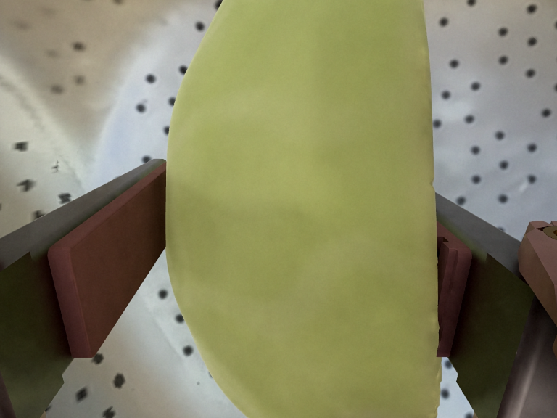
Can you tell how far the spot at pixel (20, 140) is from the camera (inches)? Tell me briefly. The spot at pixel (20, 140) sits about 5.9 inches away.
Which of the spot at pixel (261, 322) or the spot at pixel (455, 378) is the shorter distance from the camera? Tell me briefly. The spot at pixel (261, 322) is nearer the lens.
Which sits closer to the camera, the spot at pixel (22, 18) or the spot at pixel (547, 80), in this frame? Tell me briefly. The spot at pixel (22, 18), by the look of it.
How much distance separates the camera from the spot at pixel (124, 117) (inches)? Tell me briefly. It's 6.5 inches away.
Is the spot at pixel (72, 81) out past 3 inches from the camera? Yep
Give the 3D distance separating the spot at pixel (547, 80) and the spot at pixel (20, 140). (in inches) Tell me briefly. About 9.5 inches.
